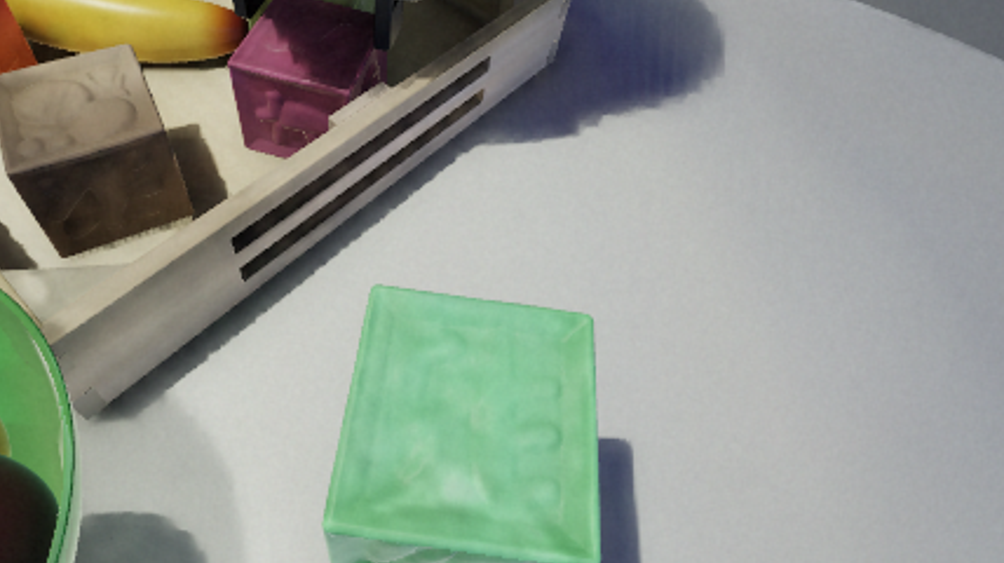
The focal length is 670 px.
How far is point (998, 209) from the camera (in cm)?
33.6
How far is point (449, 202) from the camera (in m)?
0.309
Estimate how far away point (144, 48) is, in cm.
32.7
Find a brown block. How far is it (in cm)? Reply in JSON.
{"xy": [62, 130], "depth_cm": 24.8}
